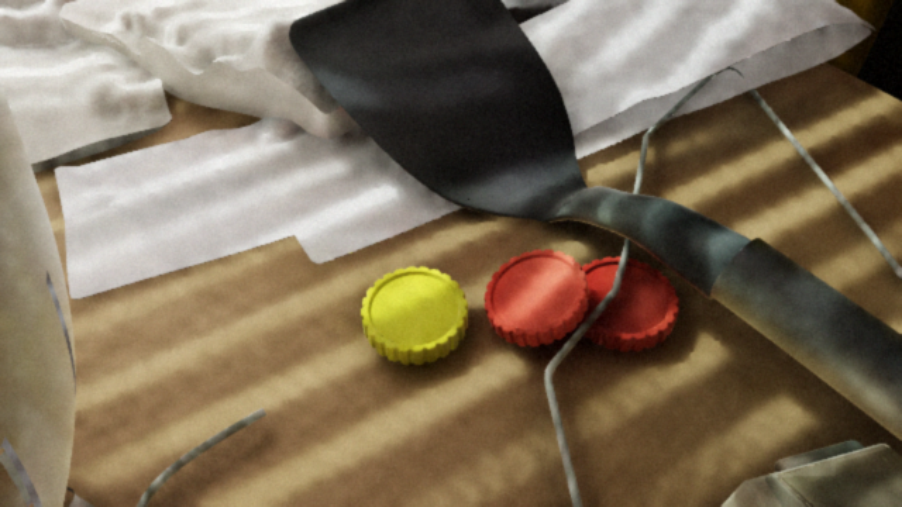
[INFO] the yellow disc located at (419, 304) real width (cm): 3.2
[INFO] the red disc located at (550, 290) est. width (cm): 3.2
[INFO] camera depth of the black spatula located at (408, 72) (cm): 27.6
